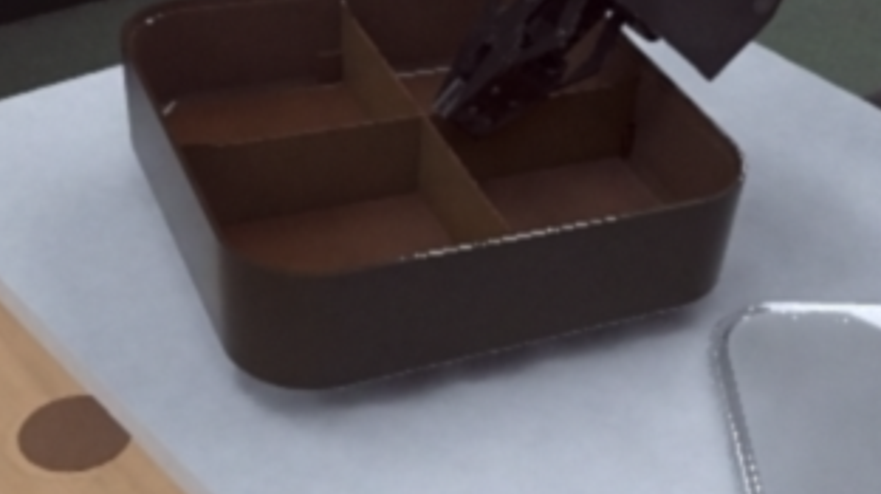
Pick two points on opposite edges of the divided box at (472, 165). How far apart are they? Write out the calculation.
Physical size ≈ 27.7 cm
Opposite edges: (158, 205), (727, 134)
Size in the image = √((727 − 158)² + (205 − 134)²) = 573 px
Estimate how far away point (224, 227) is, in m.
0.69
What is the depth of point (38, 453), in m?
0.61
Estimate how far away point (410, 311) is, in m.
0.61
